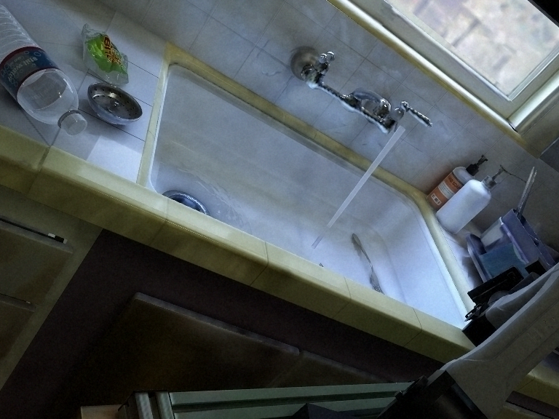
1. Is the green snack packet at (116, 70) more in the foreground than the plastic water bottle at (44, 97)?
No
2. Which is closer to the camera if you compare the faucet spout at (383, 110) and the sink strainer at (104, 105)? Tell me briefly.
It's the sink strainer.
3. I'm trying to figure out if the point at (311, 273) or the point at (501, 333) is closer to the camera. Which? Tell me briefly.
The point at (501, 333) is closer.
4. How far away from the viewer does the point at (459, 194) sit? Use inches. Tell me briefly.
About 50.8 inches.
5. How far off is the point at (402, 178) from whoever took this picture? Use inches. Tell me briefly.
Roughly 54.4 inches from the viewpoint.
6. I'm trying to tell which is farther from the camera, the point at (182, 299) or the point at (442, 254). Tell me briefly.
Probably the point at (442, 254).
